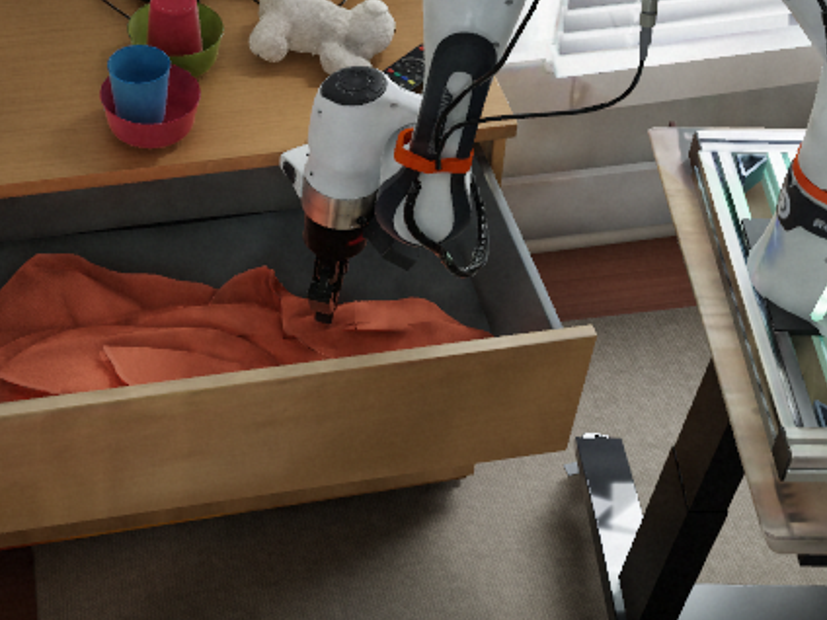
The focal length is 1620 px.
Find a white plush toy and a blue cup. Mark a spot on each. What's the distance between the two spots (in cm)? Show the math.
White plush toy: pixel (346, 34), depth ≈ 199.5 cm
Blue cup: pixel (137, 86), depth ≈ 186.1 cm
Offset in the image plane ≈ 25.7 cm
Depth offset = 199.5 − 186.1 = 13.4 cm
Straight-line distance = √(offset in the image plane² + depth offset²) = √(25.7² + 13.4²) = 29.0 cm
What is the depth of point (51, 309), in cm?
198.0
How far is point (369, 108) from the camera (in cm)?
169.9
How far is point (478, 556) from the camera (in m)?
2.403
